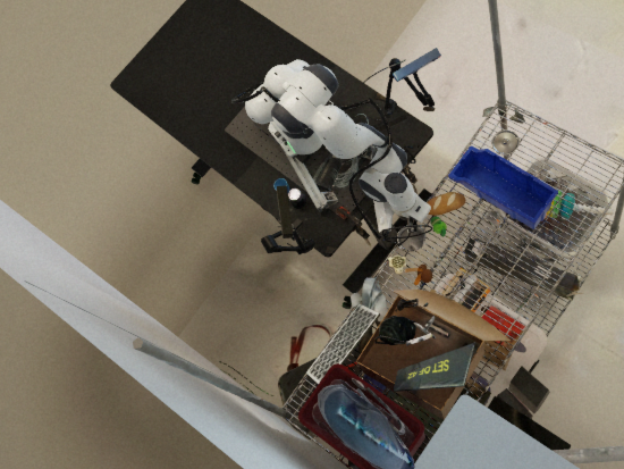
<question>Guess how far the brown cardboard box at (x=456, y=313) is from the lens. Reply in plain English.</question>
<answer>The depth of the brown cardboard box at (x=456, y=313) is 8.9ft.</answer>
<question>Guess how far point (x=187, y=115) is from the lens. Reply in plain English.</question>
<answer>The depth of point (x=187, y=115) is 10.6ft.</answer>
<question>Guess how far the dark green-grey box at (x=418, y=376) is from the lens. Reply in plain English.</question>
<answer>The depth of the dark green-grey box at (x=418, y=376) is 8.1ft.</answer>
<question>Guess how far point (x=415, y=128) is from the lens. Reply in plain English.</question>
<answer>The depth of point (x=415, y=128) is 9.8ft.</answer>
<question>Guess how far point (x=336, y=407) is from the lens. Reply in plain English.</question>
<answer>The depth of point (x=336, y=407) is 7.5ft.</answer>
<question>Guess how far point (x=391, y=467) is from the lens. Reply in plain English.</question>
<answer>The depth of point (x=391, y=467) is 7.3ft.</answer>
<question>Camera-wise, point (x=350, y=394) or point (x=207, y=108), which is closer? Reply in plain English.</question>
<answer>When point (x=350, y=394) and point (x=207, y=108) are compared by distance to the camera, the closer is point (x=350, y=394).</answer>
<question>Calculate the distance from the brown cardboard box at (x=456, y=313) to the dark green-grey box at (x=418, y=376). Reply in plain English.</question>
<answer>The segment joining the brown cardboard box at (x=456, y=313) and the dark green-grey box at (x=418, y=376) has a length of 1.1ft.</answer>
